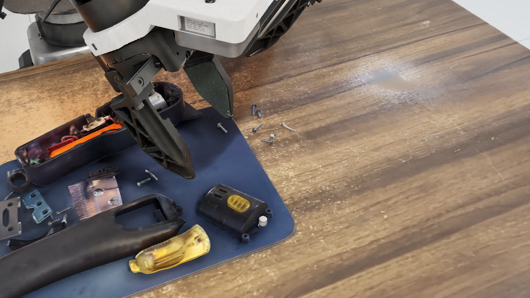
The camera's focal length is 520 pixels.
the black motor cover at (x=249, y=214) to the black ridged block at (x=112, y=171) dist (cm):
13.2
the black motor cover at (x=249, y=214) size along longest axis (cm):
5.2
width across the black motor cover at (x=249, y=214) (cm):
3.2
